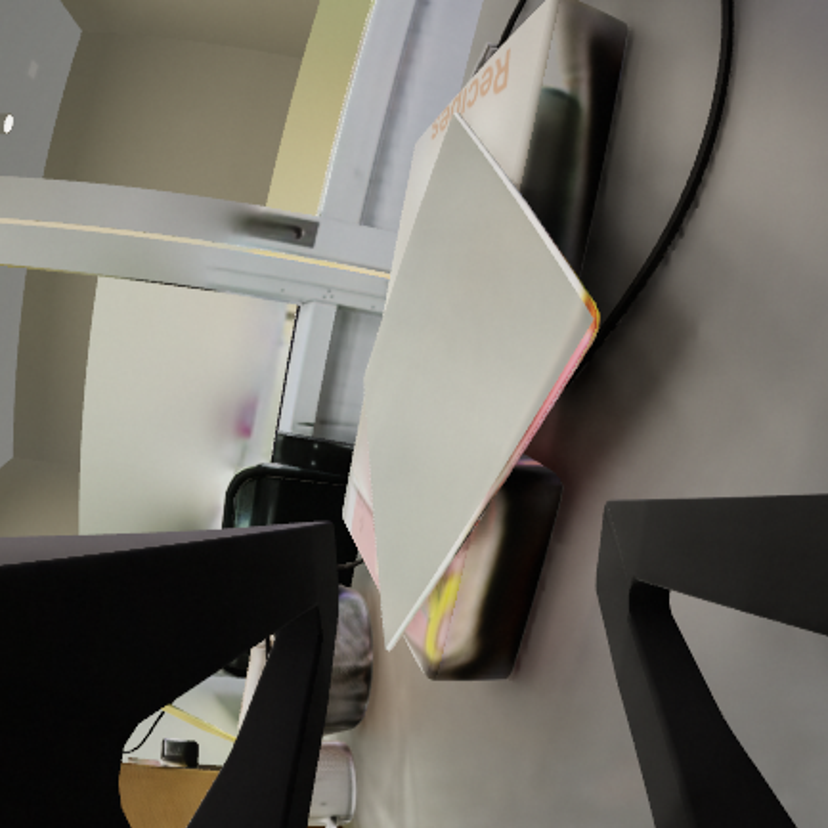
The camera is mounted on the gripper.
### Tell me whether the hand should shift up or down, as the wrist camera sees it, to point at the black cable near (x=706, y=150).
Up.

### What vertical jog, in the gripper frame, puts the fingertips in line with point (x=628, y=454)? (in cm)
Down: 1.8 centimetres.

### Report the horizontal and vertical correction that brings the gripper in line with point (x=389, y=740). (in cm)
Left: 3.4 centimetres, then down: 27.3 centimetres.

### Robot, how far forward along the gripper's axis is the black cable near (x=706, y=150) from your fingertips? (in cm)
About 10.5 centimetres.

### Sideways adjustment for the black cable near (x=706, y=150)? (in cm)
Right: 8.4 centimetres.

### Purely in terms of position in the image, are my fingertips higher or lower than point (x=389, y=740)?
Higher.

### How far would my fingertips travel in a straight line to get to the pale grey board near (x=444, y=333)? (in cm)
About 19.1 centimetres.

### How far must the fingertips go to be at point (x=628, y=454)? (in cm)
About 12.9 centimetres.

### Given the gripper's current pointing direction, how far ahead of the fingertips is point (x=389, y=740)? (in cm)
About 24.4 centimetres.

